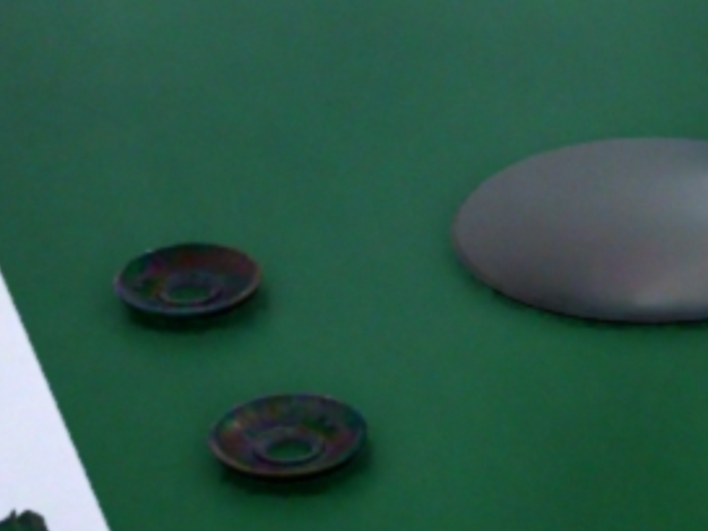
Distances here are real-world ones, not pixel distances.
distance the spot at (652, 318) and the spot at (305, 253)
=> 10.7 cm.
I want to know how far the spot at (305, 253) is from the camera.
=> 105.1 cm.
If I'm looking through this camera, how far away is the spot at (652, 318)?
=> 100.1 cm.
Along the viewing direction, how far away is the spot at (193, 11)?
=> 120.1 cm.
please estimate depth for the spot at (511, 3)
=> 119.4 cm.
Could you check which is nearer to the camera, the spot at (391, 55) or the spot at (251, 352)?
=> The spot at (251, 352).
Roughly how far is the spot at (251, 352) from the spot at (193, 11) in the actual scene?
=> 22.6 cm.
Tell me the distance from the camera to the spot at (27, 287).
=> 104.2 cm.
